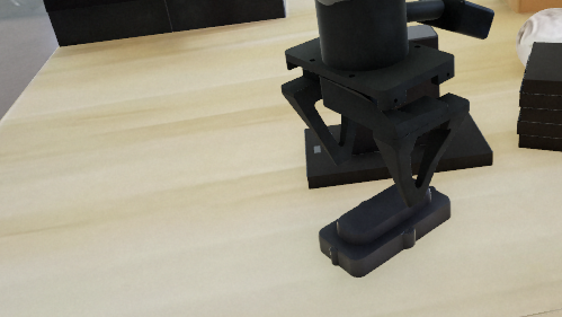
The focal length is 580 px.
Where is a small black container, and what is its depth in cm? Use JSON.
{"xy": [356, 235], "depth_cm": 41.2}
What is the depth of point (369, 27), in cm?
34.2
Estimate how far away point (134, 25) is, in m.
0.940
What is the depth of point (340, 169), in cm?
50.9
